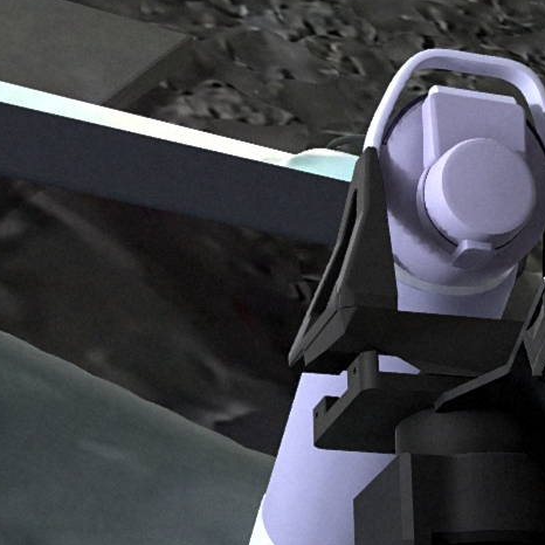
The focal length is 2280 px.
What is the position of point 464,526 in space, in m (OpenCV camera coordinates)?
(0.062, 0.082, 0.736)

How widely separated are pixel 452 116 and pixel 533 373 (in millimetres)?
141

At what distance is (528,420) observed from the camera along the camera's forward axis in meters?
0.760

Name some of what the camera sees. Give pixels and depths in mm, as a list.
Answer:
- lavender bottle lid (452,181): 790 mm

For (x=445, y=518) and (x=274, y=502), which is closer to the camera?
(x=445, y=518)

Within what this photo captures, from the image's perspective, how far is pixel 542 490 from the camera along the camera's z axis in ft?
2.440

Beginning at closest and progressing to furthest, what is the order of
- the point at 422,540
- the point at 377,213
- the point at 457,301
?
1. the point at 422,540
2. the point at 377,213
3. the point at 457,301

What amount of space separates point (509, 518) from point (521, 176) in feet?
0.426

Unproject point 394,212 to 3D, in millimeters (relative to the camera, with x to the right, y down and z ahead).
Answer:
(43, -21, 806)

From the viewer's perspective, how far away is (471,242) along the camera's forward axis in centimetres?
79.3

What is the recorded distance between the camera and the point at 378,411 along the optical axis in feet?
2.512

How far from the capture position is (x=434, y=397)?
75.4 cm

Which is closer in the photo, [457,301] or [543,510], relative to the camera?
[543,510]

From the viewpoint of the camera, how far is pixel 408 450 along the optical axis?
0.767 m

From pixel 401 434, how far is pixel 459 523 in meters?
0.049

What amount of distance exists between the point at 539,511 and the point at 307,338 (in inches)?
4.11

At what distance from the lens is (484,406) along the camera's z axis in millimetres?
754

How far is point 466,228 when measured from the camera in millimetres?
788
